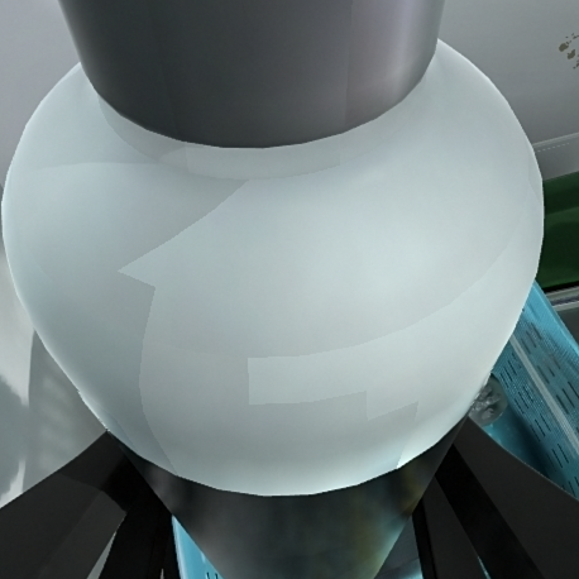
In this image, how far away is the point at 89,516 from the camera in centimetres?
7.3

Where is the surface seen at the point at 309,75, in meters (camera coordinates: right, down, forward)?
(0.001, -0.012, 0.028)

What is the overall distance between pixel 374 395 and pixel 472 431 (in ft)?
0.18

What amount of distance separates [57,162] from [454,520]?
90mm

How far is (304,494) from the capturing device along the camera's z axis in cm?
4.8

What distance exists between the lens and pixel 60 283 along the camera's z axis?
0.04 m

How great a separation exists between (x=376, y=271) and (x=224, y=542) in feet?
0.17

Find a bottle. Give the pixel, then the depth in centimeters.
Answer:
[220, 271], 3.4 centimeters

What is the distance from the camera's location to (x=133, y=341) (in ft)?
0.12

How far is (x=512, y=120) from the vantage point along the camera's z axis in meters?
0.04

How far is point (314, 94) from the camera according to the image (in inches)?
1.15

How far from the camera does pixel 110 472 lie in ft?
0.26

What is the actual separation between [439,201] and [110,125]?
0.078 ft

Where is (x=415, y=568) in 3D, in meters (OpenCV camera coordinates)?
(0.061, 0.135, 0.286)

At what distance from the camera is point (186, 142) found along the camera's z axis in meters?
0.03
